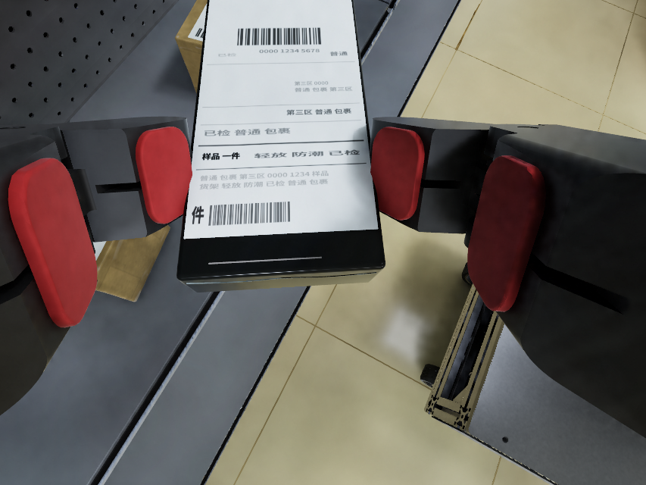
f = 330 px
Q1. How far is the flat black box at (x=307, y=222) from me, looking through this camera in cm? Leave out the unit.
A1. 13.6

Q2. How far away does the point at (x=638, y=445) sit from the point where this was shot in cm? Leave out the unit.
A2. 57.7

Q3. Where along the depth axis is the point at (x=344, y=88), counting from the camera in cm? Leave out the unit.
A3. 16.4

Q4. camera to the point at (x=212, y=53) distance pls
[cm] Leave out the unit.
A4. 16.6

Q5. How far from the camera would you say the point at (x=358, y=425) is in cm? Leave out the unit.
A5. 90.8

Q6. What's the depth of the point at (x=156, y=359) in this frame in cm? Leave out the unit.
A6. 33.5

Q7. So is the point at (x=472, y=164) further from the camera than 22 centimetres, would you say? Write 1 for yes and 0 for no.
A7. 0

